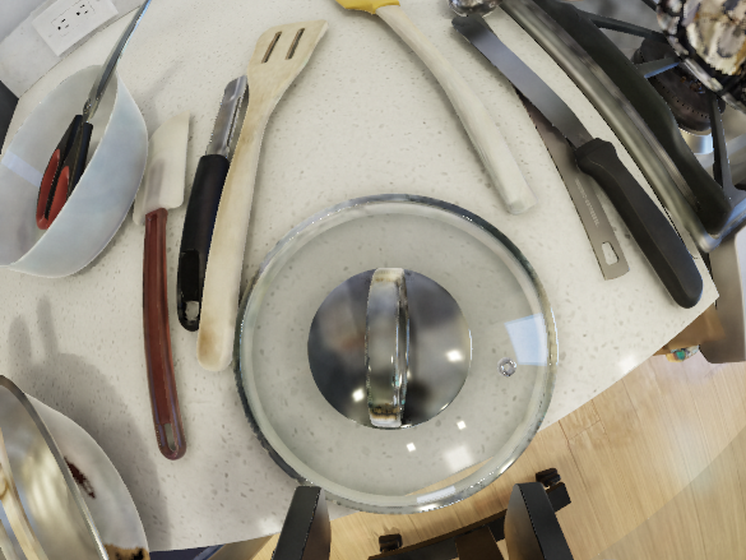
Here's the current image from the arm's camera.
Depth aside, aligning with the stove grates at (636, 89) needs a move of 0.161 m to the right and 0.165 m up.
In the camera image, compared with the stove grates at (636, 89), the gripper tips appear lower.
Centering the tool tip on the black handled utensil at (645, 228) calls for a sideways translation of 0.146 m to the right.
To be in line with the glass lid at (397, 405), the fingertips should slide 0.008 m to the left.
